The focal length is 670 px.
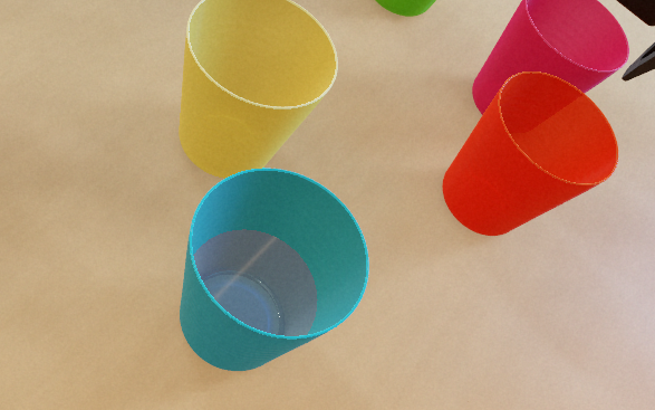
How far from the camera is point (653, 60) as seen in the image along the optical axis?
1.336ft

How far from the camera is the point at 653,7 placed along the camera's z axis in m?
0.30

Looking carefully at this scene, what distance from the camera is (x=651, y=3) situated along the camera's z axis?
302mm

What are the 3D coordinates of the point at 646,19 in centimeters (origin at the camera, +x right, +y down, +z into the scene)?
(14.5, -8.4, 31.1)

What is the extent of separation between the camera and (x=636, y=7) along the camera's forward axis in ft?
1.01

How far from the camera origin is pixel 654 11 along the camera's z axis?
304 millimetres

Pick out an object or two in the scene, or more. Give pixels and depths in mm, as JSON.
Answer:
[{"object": "red plastic cup", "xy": [556, 141], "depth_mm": 423}, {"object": "blue plastic cup", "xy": [244, 275], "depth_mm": 313}, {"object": "yellow plastic cup", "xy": [271, 46], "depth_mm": 372}]

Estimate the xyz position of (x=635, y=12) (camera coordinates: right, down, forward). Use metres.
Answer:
(0.141, -0.088, 0.312)

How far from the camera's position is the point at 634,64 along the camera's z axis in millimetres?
435

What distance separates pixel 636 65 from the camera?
42.5 centimetres

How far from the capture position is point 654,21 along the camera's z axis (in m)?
0.31
